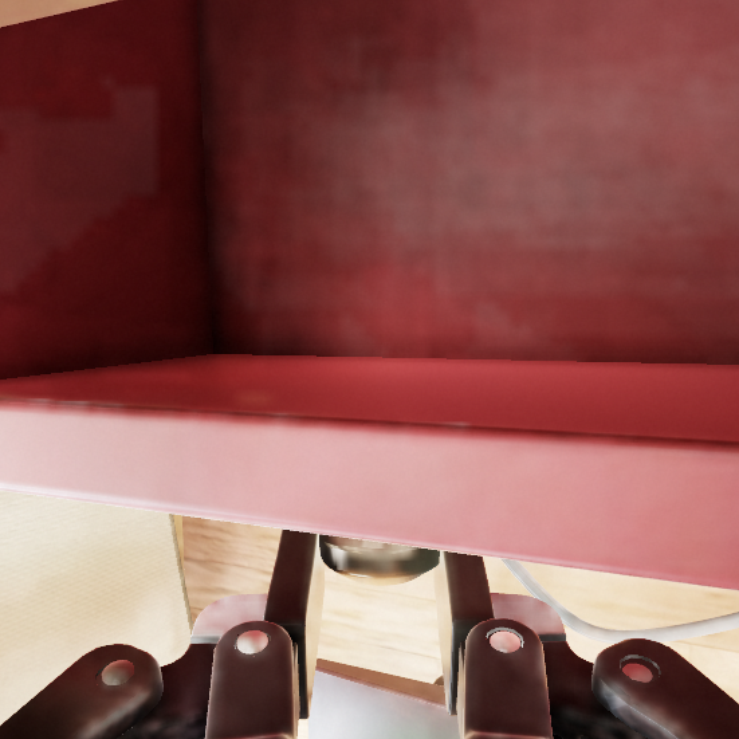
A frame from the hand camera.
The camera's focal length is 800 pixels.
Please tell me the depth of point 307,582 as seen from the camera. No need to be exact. 14 cm
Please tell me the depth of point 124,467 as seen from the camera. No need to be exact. 12 cm
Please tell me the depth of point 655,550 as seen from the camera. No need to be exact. 9 cm
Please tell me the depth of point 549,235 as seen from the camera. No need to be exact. 18 cm
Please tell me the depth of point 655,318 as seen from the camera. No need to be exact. 17 cm
